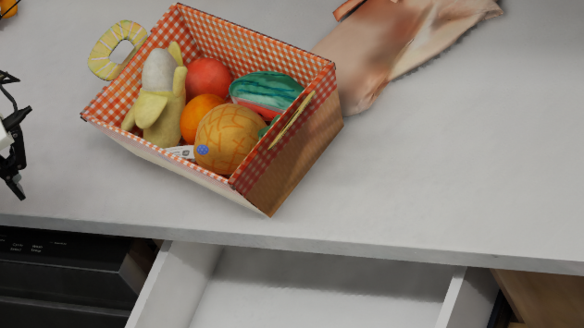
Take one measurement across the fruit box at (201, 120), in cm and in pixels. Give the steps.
Physical size ≈ 18.1 cm
Opposite edges: (177, 173), (246, 27)
Apparent size = √((246 - 177)² + (173 - 27)²) = 161 px
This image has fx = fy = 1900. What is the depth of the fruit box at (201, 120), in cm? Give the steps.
Depth = focal length · physical size / apparent size = 1900 · 18.1 / 161 = 213.6 cm
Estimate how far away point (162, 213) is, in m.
2.147
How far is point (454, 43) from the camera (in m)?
2.115
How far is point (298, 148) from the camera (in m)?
2.057
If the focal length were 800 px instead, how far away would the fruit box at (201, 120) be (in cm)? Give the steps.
Depth = focal length · physical size / apparent size = 800 · 18.1 / 161 = 89.9 cm
